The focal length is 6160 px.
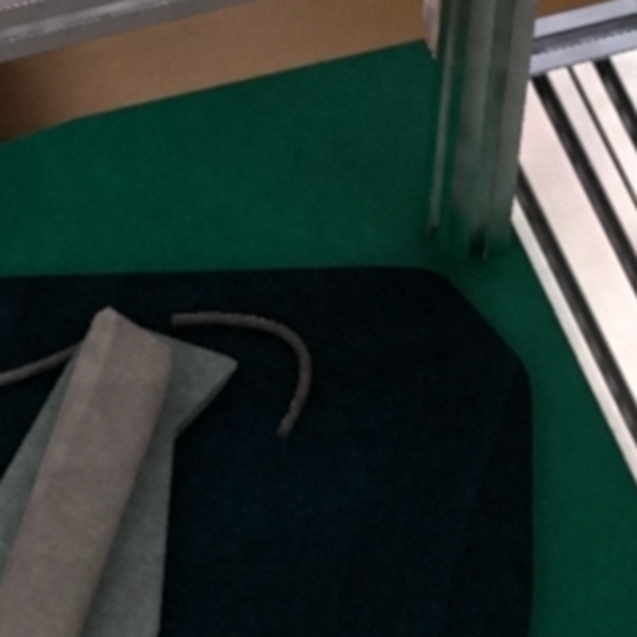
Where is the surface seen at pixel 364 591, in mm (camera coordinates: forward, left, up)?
(2498, -19, -111)

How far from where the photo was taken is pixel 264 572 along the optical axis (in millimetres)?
2498

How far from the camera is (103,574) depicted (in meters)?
2.48

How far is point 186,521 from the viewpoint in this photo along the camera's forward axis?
2.51 m

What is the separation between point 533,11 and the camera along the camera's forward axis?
246.2cm

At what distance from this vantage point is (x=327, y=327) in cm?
257.0

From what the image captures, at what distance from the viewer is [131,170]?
8.581 feet

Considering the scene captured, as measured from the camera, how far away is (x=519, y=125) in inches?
99.57

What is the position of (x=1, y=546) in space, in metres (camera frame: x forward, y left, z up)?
(2.478, 0.128, -0.092)

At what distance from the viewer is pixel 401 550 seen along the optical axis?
251.2 centimetres
